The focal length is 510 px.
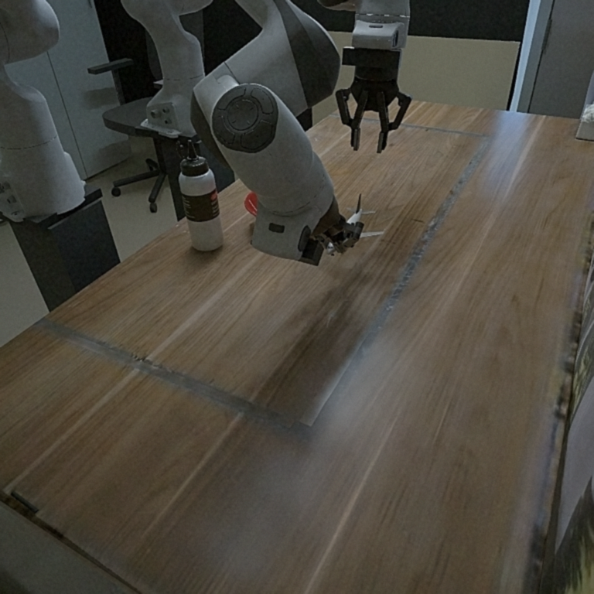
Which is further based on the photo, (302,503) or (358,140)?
(358,140)

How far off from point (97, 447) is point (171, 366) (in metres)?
0.15

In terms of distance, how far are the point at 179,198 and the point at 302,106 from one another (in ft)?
3.35

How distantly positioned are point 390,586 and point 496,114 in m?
1.34

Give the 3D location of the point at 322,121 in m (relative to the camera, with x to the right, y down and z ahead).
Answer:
(0.072, -0.504, 1.457)

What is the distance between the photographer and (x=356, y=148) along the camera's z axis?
0.93 m

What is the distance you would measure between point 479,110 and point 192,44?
822 millimetres

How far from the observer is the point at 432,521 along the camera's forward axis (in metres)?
0.51

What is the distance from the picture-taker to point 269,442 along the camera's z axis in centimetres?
59.8

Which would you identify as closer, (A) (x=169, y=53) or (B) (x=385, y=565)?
(B) (x=385, y=565)

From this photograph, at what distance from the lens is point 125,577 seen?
0.48 m

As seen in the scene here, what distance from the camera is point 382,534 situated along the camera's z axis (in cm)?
50.6

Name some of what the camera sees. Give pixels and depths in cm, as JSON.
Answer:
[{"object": "white bottle", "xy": [197, 201], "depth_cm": 87.0}]

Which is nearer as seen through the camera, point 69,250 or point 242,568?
point 242,568

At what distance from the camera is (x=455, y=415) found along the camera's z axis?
616 millimetres

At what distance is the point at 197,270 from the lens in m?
0.89

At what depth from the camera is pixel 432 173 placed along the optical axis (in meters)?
1.15

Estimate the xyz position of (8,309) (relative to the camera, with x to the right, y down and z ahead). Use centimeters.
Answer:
(-128.5, 5.7, 225.8)
